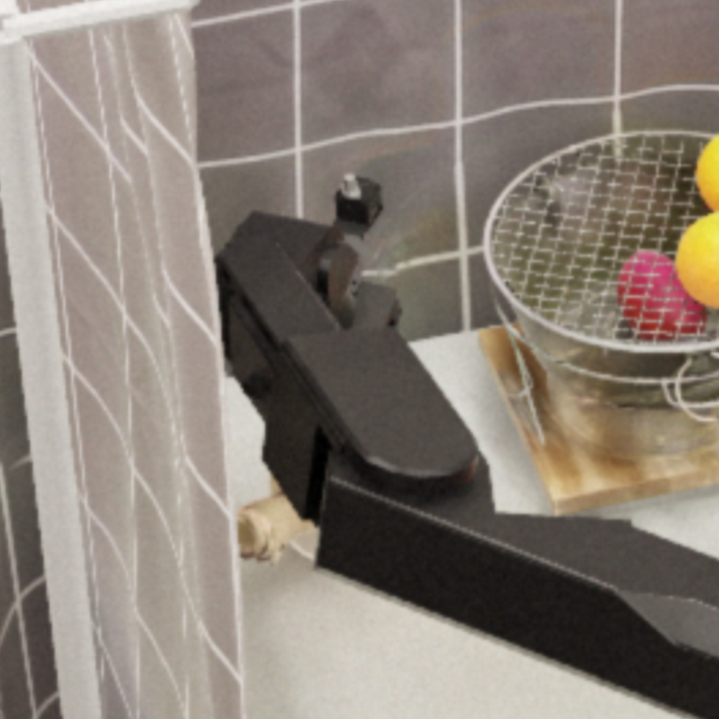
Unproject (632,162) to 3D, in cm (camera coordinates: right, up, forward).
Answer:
(20.2, 14.6, 340.0)

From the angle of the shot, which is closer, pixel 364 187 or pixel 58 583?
pixel 58 583

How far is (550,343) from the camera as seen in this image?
129.06 inches

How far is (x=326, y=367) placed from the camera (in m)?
2.861

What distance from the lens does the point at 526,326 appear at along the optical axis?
10.827 ft

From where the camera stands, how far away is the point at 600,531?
2.779 meters

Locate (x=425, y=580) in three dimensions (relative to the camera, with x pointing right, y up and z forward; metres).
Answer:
(0.040, -0.135, 2.790)

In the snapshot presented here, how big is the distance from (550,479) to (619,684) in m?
0.567

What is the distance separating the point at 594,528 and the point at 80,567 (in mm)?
395

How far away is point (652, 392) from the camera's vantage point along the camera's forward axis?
328.1cm

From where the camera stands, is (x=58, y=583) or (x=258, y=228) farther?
(x=258, y=228)

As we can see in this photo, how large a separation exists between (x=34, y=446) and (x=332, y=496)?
0.369 m

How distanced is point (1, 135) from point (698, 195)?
1.151m

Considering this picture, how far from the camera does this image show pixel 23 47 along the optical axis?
7.562 feet

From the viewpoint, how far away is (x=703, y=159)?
330.0 centimetres

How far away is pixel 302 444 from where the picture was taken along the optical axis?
2.863 m

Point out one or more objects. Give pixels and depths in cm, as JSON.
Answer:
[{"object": "metal stove bowl", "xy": [613, 389], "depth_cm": 328.5}]
